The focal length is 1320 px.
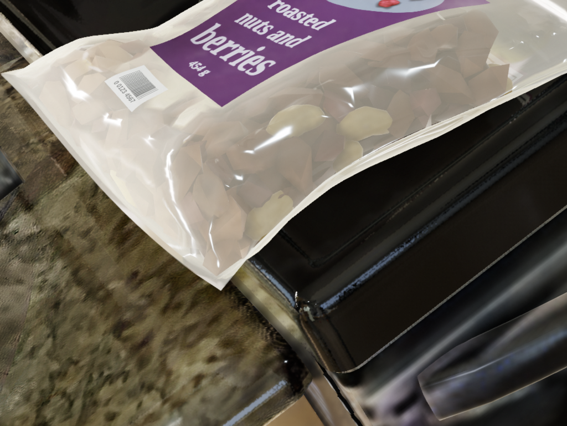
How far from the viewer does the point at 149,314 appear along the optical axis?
0.576 meters

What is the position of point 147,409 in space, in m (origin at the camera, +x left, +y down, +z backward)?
(0.055, 0.079, -0.532)

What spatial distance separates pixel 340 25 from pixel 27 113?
35.3 centimetres

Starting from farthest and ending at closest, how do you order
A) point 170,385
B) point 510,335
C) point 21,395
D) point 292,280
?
point 21,395, point 170,385, point 510,335, point 292,280

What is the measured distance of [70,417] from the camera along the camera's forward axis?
54.8 cm

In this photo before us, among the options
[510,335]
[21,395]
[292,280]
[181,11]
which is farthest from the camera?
[181,11]

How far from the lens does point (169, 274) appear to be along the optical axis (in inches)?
23.36

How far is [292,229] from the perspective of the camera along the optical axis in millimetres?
477

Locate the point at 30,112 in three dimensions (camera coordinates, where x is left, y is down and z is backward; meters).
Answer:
(0.147, -0.058, -0.767)

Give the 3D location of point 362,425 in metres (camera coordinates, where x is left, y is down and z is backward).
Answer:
(-0.030, 0.080, -0.501)

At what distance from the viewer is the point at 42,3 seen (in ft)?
2.369

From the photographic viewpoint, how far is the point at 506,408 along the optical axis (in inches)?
20.09

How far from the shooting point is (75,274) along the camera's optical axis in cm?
62.4

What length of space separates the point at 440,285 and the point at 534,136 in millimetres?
60

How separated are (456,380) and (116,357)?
16.0 cm

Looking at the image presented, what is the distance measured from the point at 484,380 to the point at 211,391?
0.114 m

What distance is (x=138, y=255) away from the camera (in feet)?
2.012

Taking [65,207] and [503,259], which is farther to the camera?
[65,207]

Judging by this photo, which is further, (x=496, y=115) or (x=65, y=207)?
(x=65, y=207)

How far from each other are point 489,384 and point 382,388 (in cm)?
3.9

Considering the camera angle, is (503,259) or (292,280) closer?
(292,280)

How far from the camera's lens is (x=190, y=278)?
586mm

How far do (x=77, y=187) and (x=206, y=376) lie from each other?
0.185 meters
